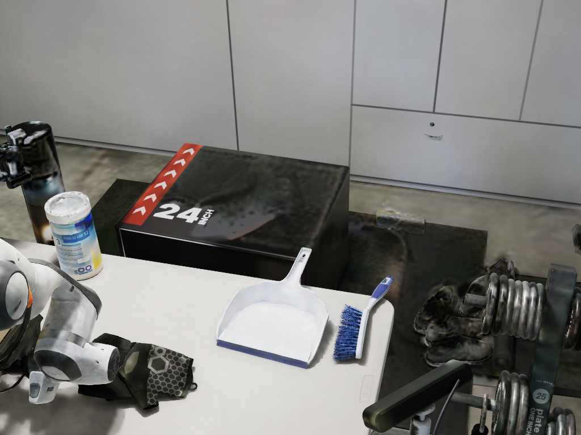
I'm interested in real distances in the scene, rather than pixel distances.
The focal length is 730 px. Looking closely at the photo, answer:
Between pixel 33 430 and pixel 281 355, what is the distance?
55.0 centimetres

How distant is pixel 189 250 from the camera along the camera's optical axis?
2673 mm

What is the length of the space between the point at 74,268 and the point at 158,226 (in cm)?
82.8

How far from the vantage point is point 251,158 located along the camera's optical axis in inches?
121.50

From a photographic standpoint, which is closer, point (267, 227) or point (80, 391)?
point (80, 391)

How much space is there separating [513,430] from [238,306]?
0.688 meters

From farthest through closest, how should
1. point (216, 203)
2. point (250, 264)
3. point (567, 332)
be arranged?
point (216, 203) > point (250, 264) > point (567, 332)

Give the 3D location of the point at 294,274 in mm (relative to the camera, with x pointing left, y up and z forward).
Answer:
(-9, -144, 1833)

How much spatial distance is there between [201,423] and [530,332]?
713 mm

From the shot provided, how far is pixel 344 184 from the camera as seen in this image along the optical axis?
2.952 meters

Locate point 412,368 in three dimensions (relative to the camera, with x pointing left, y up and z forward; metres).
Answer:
(-0.462, -0.574, 2.780)

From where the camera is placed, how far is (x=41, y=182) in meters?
1.973

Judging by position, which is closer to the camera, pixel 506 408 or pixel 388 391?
pixel 506 408

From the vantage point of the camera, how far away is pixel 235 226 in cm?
269.4

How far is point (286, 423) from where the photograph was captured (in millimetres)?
1533

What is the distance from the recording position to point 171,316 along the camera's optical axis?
1800 millimetres

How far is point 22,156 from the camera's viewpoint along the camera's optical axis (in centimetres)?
192.4
